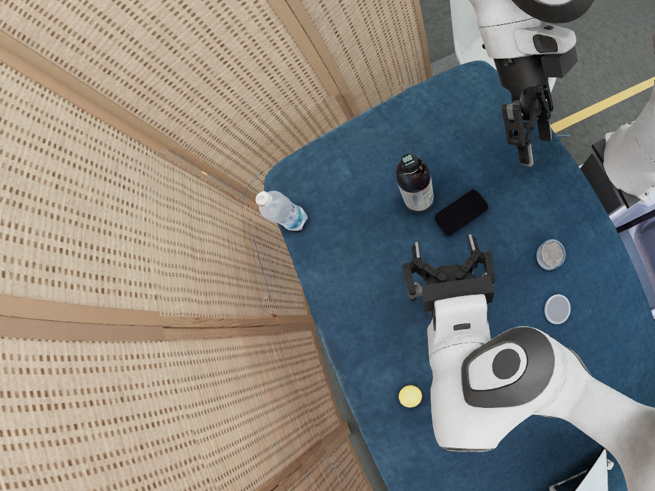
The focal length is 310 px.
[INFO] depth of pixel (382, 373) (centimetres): 60.2
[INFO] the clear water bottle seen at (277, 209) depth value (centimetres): 61.6
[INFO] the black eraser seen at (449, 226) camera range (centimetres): 59.6
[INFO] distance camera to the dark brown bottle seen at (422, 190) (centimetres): 52.2
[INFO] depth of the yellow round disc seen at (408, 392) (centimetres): 56.7
